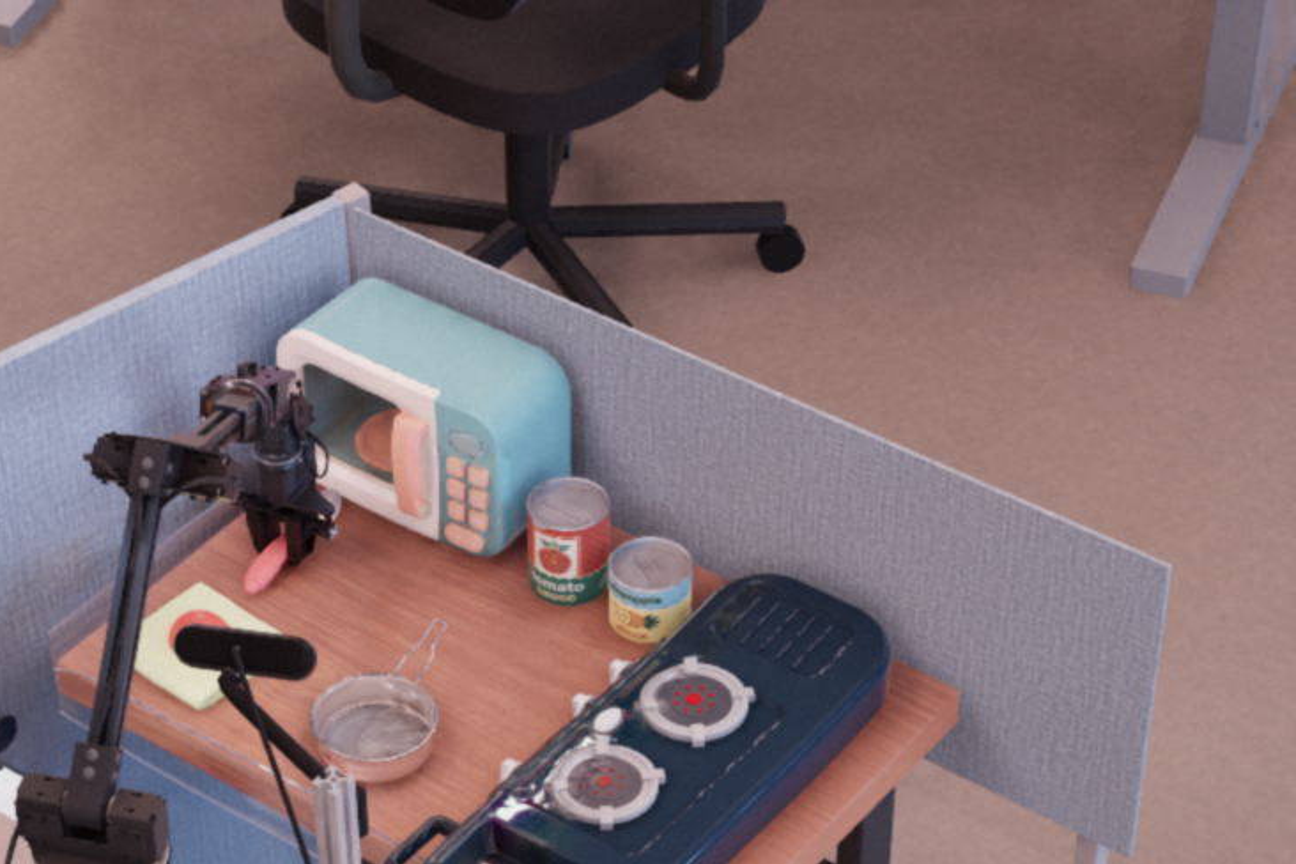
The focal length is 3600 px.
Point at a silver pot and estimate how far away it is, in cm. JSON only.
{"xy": [386, 710], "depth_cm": 280.5}
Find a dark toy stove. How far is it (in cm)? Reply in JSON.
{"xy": [677, 744], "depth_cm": 270.7}
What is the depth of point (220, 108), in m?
4.717
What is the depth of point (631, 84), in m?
3.901
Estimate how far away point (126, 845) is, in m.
2.545
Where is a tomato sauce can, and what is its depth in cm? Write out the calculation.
Position in the image: (574, 572)
Edges: (567, 476), (567, 605)
Size in pixels = 605 − 476 = 129 px
Physical size ≈ 10.3 cm
Depth = focal length × physical size / size in pixels = 3600 × 10.3 / 129 = 287.4 cm
